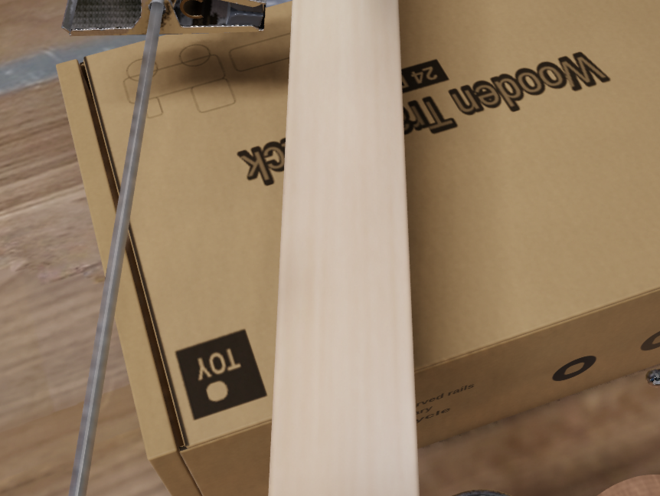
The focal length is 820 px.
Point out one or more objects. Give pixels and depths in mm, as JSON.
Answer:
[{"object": "long wooden beam", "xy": [334, 307], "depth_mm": 165}]

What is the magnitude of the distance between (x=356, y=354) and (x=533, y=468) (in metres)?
0.12

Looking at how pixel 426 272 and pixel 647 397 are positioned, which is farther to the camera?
pixel 647 397

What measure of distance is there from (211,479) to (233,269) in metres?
0.06

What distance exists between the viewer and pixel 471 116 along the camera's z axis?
0.25 meters

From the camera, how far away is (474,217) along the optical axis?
0.756ft

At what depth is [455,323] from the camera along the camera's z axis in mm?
212

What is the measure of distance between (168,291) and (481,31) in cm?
13.6

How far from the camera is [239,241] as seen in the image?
0.23 m

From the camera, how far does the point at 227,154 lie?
0.25 metres

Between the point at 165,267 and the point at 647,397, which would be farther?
the point at 647,397

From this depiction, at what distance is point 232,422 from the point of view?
0.20m

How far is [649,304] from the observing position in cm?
22.4

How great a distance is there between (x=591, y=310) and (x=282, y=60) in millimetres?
126

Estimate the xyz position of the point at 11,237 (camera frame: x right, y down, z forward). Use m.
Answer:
(-0.122, -0.004, 0.309)

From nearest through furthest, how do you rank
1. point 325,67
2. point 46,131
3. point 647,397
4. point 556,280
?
point 325,67
point 556,280
point 647,397
point 46,131

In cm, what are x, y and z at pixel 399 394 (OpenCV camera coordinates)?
(1.3, 2.8, 15.7)

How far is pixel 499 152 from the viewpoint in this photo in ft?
0.80
